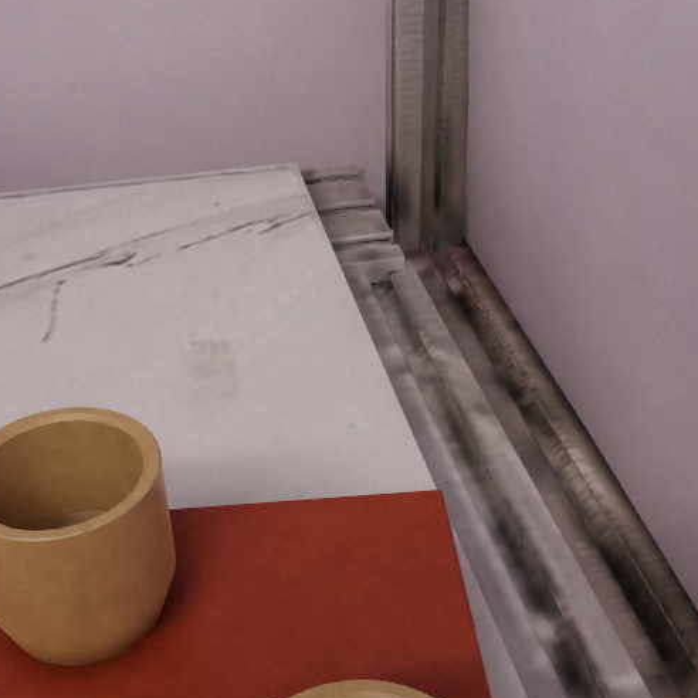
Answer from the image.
Is point (586, 539) in excess of 0.14 meters from the lens?

yep

Give the range difference of point (321, 458) relative to the cup at (100, 538). Use a full sentence.

The difference in camera distance, point (321, 458) minus the cup at (100, 538), is 0.105 meters.

how far away is point (156, 551) from the camera in this shot
Use a full sentence.

The depth of point (156, 551) is 0.198 meters.

From the camera's viewpoint, is point (12, 263) closer in than point (368, 491)?

nope

Estimate the camera's range to point (227, 212). Use a full sentence.

Looking through the camera, point (227, 212) is about 0.410 meters away.

What's the distance from my viewpoint to point (562, 511)? Use a full sentence.

The camera sees point (562, 511) at a depth of 0.334 meters.

How far would I have to move to get from point (368, 491) to the cup at (100, 538) in a straight line? Use a full sentence.

Going straight from point (368, 491) to the cup at (100, 538) covers 0.105 meters.

How far off is point (156, 551) from point (321, 458)? Use a full sentence.

Taking depth into account, point (321, 458) and point (156, 551) are 0.096 meters apart.

